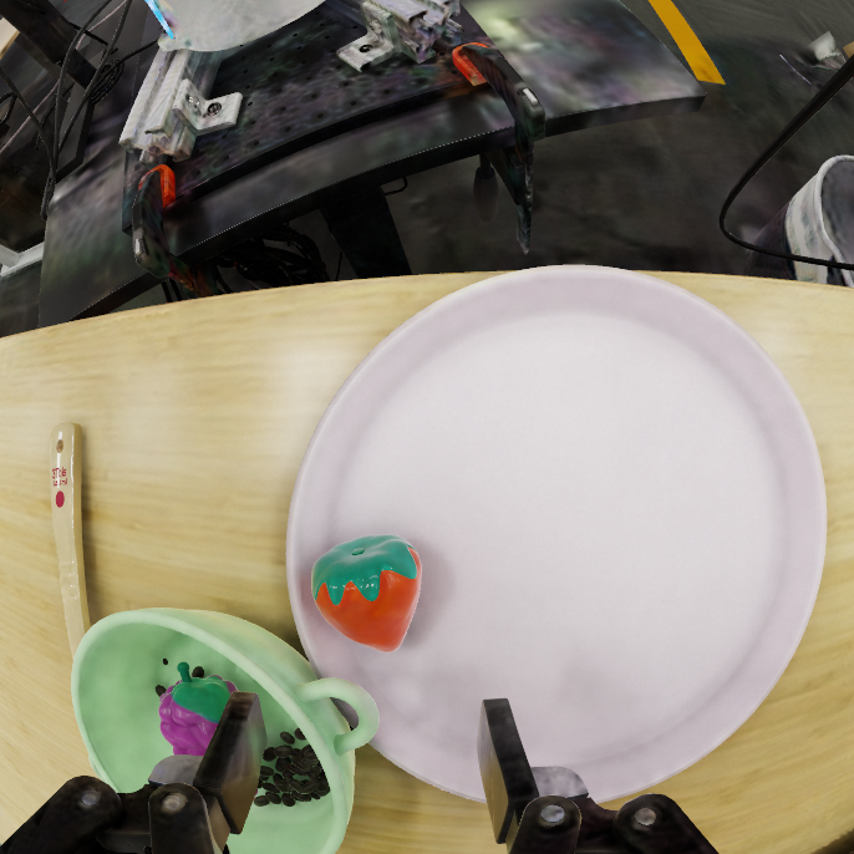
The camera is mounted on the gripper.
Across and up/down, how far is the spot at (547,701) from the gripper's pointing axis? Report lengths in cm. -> 7.6 centimetres right, 5.4 centimetres down
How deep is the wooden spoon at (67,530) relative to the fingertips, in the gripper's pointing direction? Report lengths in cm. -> 11.2 centimetres
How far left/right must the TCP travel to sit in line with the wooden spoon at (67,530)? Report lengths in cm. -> 19.5 centimetres left
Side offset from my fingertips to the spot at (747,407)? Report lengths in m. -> 0.175 metres right
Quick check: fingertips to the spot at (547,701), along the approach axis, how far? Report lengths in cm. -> 5.5 centimetres
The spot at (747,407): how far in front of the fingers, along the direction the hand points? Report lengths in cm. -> 6.9 centimetres
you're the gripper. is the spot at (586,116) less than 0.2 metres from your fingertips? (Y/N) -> N
